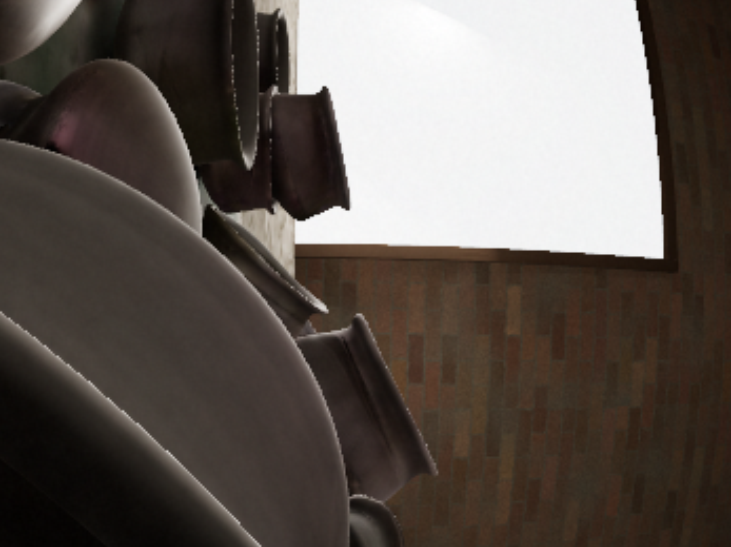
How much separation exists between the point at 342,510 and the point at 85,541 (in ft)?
0.317

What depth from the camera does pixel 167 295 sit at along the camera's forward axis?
0.079 meters

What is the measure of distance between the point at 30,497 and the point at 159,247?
0.116m

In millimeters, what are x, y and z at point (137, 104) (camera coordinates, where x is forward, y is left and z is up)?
(233, 100, 79)

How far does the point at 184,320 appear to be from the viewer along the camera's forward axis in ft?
0.257

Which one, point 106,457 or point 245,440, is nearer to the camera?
point 106,457

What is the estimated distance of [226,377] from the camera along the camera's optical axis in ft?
0.261

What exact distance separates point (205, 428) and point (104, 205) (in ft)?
0.134

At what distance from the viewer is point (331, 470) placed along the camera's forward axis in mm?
104

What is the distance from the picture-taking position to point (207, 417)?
7.1cm

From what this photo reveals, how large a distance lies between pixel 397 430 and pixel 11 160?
16.72 inches

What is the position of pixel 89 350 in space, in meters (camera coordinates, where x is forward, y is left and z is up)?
(0.059, 0.032, -0.008)

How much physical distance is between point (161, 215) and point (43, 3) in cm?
10.3

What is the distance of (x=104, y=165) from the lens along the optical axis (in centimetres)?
20.4

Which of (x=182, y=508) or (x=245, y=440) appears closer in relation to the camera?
(x=182, y=508)

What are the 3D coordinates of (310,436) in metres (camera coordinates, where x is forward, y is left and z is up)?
(0.098, 0.010, -0.029)

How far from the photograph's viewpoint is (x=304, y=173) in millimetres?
689

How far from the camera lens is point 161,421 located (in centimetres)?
6.2

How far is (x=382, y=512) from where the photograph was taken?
407 mm

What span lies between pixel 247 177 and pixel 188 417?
66.2 centimetres
